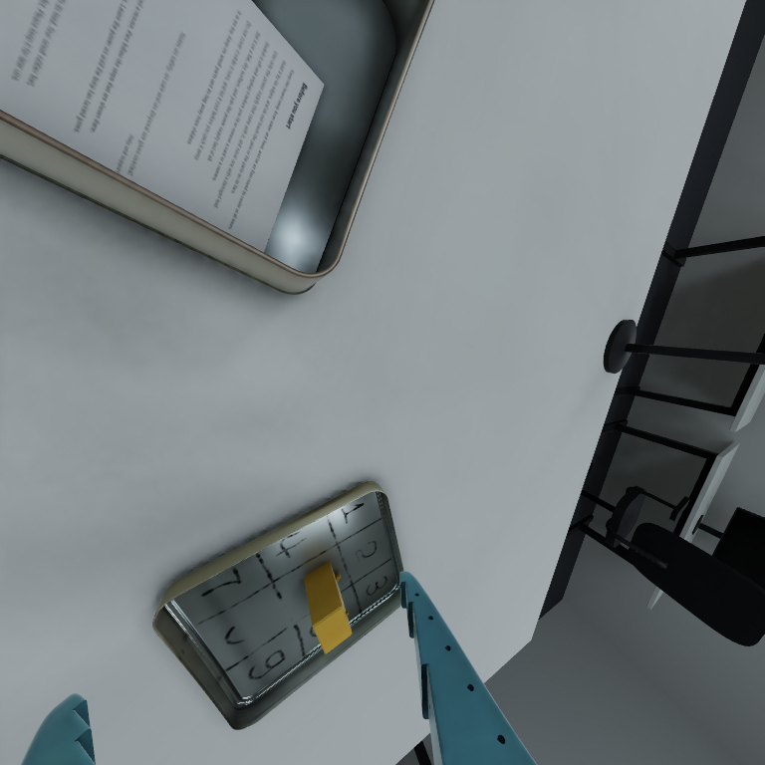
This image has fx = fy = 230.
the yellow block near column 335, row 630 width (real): 0.03 m
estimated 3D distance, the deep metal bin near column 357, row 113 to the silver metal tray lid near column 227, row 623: 0.37 m
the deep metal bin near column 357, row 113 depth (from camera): 0.14 m
